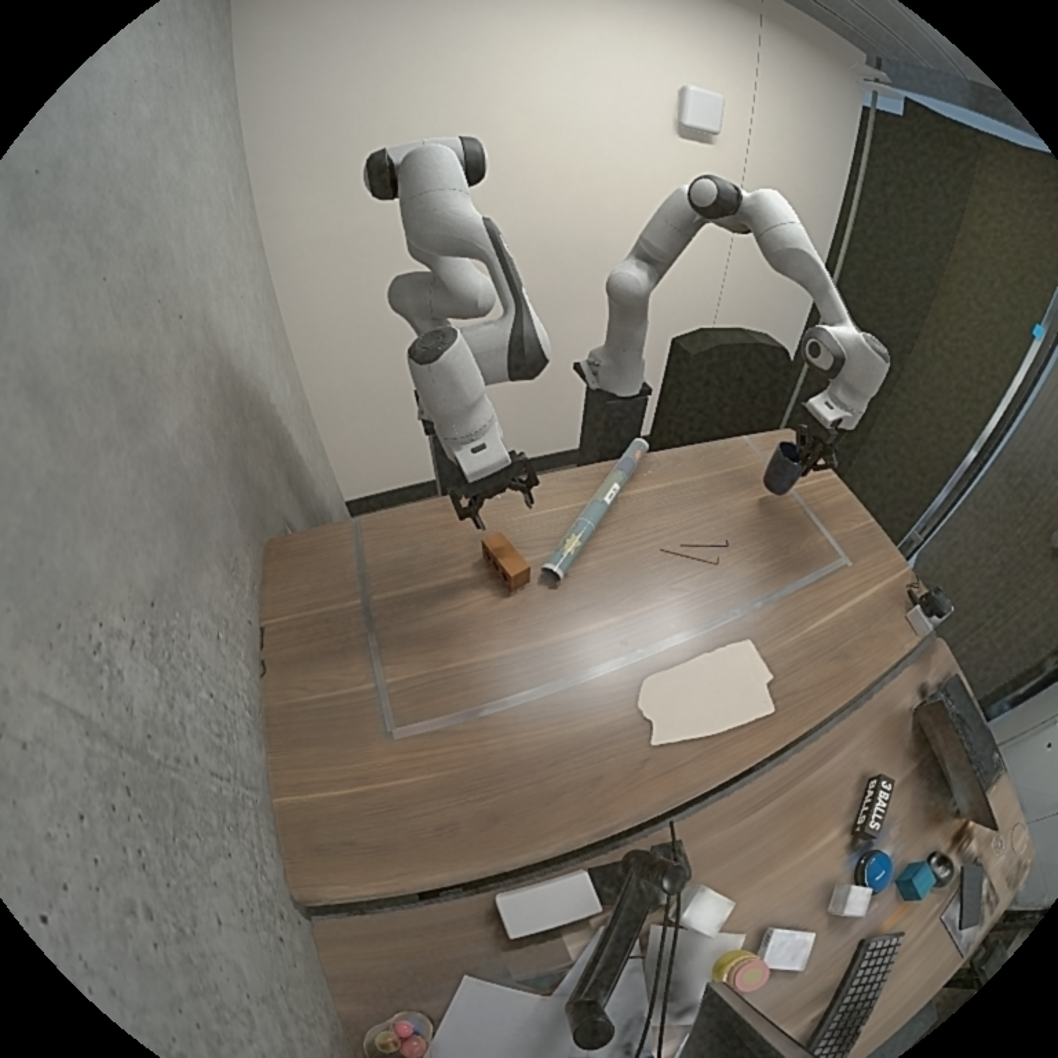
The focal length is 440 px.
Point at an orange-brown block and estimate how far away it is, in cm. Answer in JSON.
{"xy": [506, 555], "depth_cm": 79.9}
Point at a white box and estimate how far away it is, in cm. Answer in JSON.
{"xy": [533, 911], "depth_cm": 46.4}
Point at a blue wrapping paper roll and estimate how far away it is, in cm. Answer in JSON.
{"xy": [558, 568], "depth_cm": 80.4}
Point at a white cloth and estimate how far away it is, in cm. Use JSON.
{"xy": [717, 695], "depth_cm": 67.6}
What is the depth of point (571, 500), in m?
0.964
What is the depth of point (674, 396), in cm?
204.0
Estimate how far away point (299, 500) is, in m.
1.229
